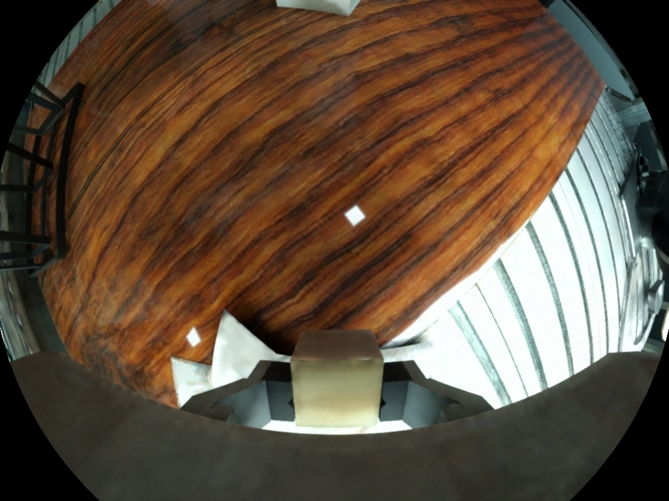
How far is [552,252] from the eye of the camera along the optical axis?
124 millimetres

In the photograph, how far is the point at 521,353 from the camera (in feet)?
0.417

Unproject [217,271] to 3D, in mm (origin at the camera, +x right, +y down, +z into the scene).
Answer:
(-66, 12, 121)

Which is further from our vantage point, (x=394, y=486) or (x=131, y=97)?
(x=131, y=97)

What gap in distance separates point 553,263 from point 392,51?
0.630 ft

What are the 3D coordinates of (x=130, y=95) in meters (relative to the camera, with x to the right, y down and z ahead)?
(-0.170, -0.129, 0.113)

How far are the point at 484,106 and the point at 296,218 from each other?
148 millimetres

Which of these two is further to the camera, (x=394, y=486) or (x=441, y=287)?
(x=441, y=287)

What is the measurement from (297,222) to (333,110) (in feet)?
0.222

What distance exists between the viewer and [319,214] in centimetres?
12.1

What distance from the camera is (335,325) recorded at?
123 mm

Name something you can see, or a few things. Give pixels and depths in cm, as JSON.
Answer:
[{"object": "small wooden block", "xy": [327, 366], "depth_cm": 6.8}]

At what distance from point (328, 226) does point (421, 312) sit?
0.230ft

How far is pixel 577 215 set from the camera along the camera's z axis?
0.123 m

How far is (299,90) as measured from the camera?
117 mm

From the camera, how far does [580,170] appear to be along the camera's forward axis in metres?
0.122

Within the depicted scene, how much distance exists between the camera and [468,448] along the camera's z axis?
0.024m
